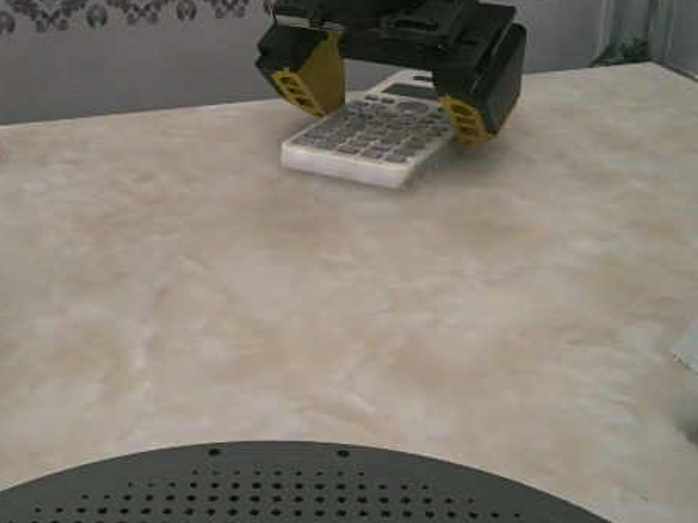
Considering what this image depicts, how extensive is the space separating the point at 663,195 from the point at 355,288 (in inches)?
7.34

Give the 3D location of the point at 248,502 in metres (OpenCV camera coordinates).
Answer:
(-0.021, 0.051, 0.241)

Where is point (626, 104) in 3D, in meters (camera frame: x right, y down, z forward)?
(0.169, -0.096, 0.708)

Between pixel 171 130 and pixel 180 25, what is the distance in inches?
5.19

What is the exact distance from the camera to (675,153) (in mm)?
631

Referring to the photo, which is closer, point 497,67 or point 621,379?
point 621,379

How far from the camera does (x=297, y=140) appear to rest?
0.601m

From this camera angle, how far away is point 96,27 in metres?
0.740

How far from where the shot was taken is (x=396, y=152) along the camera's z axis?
1.931ft

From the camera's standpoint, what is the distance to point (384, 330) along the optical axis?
0.448m

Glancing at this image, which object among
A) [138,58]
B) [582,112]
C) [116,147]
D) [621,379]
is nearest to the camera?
[621,379]

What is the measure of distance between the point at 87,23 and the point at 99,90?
46 mm

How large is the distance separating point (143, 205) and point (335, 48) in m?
0.156

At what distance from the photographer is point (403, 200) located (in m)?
0.567

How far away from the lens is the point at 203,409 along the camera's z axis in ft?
1.296

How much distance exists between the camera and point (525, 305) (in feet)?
1.539

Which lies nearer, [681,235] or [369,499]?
[369,499]
